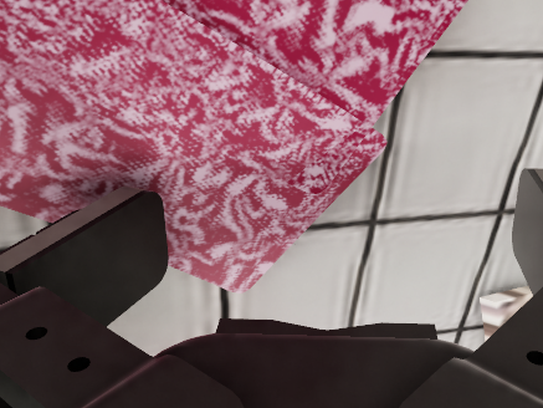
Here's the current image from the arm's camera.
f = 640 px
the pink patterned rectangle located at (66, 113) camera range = 5.0 inches.
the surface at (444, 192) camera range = 6.5 inches.
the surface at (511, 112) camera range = 6.1 inches.
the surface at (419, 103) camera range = 5.8 inches.
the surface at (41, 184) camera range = 5.4 inches.
